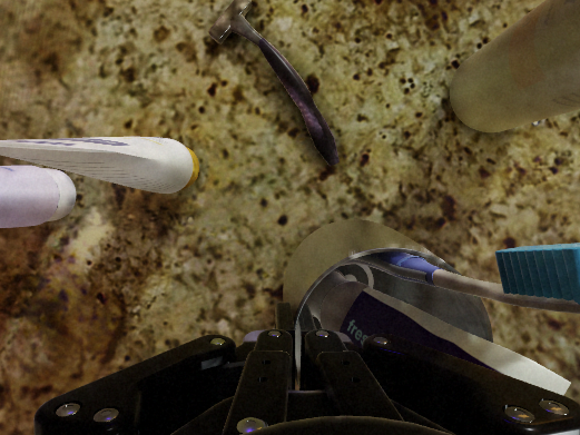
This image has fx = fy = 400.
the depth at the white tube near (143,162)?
around 133 mm
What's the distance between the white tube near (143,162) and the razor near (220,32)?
around 152 mm
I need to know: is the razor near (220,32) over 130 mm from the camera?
yep
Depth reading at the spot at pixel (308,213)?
around 267 mm
